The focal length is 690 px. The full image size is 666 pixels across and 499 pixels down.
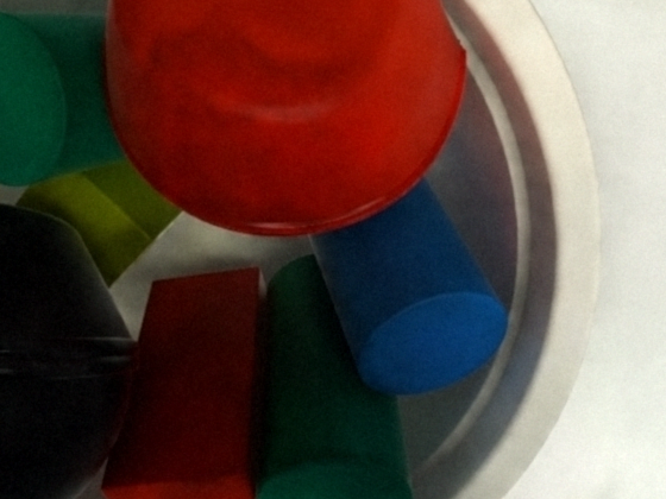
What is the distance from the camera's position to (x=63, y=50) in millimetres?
112

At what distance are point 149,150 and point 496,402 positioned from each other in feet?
0.267

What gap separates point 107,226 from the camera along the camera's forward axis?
5.73 inches

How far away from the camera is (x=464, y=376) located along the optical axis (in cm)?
14.0

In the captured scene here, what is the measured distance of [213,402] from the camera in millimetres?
141

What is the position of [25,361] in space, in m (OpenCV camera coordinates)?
(-0.048, 0.017, 0.105)

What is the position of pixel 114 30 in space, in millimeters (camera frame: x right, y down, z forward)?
(-31, -31, 95)

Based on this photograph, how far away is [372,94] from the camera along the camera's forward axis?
95 millimetres

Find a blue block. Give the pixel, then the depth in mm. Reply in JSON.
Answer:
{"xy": [428, 335], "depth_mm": 127}

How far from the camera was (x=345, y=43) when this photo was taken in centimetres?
9.3

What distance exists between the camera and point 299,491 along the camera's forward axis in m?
0.128

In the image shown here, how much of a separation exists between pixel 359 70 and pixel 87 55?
0.052 meters

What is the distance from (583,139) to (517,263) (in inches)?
1.06

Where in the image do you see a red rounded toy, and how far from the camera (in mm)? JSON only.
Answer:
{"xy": [309, 4], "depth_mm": 94}

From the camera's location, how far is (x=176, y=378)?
0.485 feet
